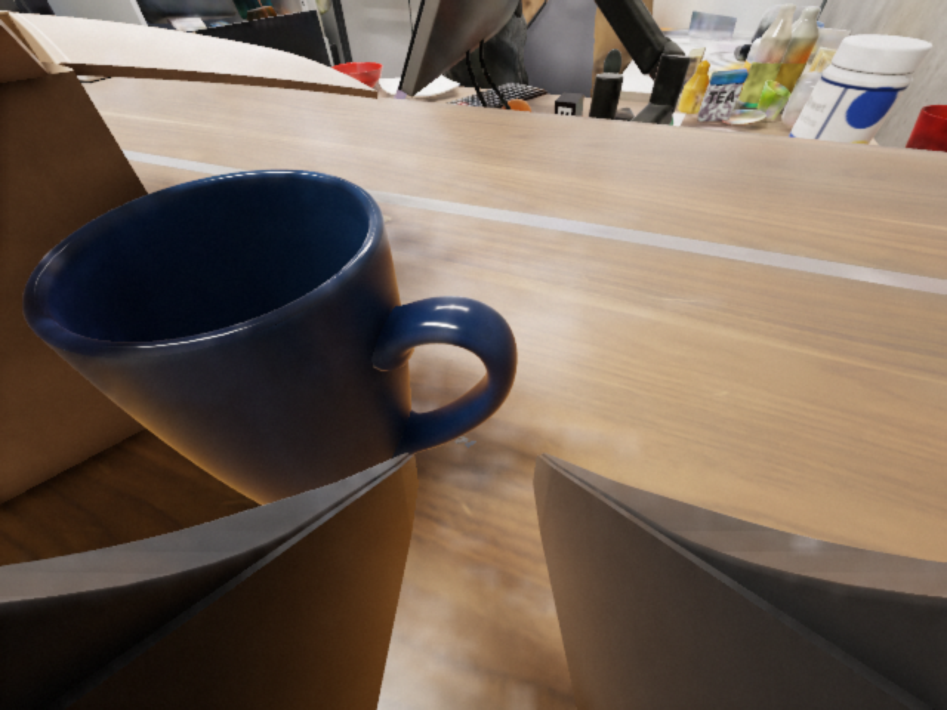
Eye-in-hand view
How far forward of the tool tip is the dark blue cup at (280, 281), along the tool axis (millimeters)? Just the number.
79
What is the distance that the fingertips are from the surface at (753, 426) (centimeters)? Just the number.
15.3
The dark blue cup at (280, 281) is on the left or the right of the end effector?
left
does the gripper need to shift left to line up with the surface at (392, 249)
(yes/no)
yes
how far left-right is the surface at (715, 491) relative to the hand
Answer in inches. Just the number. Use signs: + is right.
3.9
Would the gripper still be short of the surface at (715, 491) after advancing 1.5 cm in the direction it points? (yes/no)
yes
